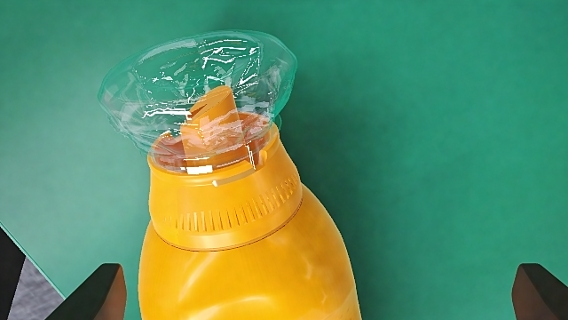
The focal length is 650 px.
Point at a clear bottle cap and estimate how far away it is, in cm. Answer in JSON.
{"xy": [182, 121], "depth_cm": 18.8}
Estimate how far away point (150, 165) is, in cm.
22.1
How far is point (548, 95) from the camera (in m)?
0.284
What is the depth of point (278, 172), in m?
0.221
